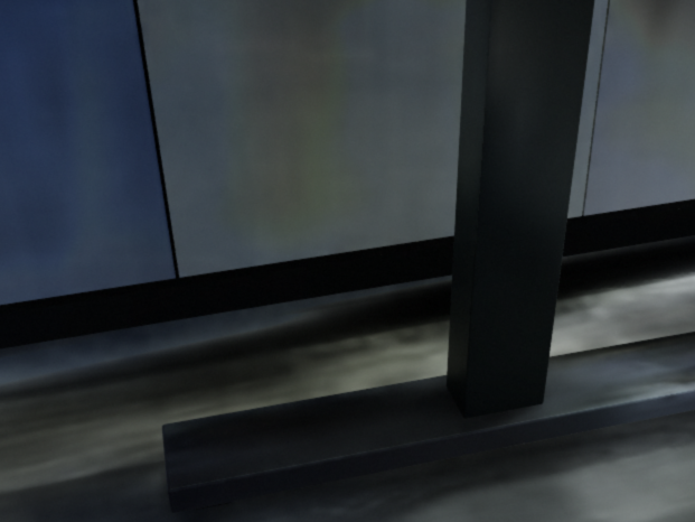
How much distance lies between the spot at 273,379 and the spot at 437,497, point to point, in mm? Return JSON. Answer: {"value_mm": 249}
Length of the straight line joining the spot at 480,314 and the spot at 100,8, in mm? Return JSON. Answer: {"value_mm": 439}
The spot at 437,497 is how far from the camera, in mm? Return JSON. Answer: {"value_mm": 784}
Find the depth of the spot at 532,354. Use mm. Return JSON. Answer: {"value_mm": 759}
